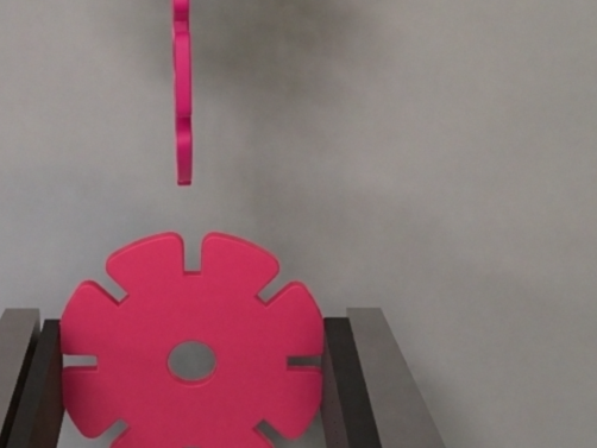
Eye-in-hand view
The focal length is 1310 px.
Of pixel (465, 156) and the pinkish red snowflake block near (207, 294), the one farther from the camera is pixel (465, 156).
Of pixel (184, 396) and pixel (446, 439), the lower depth value goes to pixel (184, 396).
Relative to the magenta snowflake block near (182, 33), pixel (498, 57) is further back by 2.1 in.
Pixel (86, 321) appears at a camera distance of 6.0 in.
